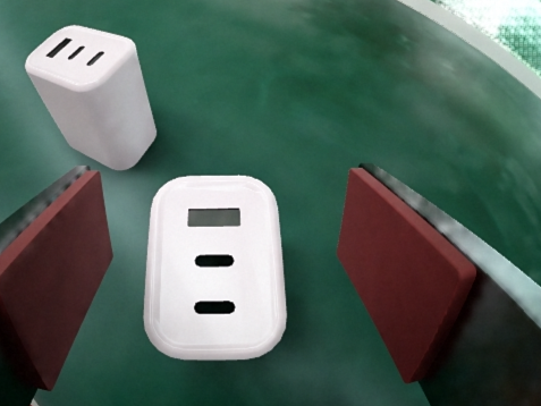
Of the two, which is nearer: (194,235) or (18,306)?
(18,306)

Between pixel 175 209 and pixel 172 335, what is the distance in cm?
2.8

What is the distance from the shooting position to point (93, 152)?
4.84 inches

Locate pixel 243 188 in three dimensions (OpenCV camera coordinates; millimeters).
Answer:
(-6, -3, 77)

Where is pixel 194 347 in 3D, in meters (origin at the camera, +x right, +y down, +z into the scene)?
(-0.014, 0.029, 0.060)

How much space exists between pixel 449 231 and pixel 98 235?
6.6cm

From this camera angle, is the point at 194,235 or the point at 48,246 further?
the point at 194,235

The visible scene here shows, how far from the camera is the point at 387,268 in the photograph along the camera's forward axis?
56mm

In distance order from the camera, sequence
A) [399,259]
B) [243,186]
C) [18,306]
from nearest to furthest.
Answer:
1. [18,306]
2. [399,259]
3. [243,186]

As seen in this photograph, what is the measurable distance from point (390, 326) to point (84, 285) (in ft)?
0.19

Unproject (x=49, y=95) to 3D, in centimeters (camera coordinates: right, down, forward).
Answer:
(-8.1, -3.8, 9.5)

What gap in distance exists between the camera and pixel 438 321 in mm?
40

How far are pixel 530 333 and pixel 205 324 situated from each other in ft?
0.18

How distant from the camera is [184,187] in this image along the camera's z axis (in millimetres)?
75

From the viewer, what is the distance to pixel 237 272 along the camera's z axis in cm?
6.8

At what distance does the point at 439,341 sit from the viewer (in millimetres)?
42

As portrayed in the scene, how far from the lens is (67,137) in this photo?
123 mm

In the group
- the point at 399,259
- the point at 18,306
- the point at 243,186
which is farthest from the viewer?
the point at 243,186

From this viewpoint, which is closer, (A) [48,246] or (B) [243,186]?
(A) [48,246]

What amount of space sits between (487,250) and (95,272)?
0.07 m

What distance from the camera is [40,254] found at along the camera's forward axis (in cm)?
3.8

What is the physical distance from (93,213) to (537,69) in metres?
0.37

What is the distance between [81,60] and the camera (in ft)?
0.30
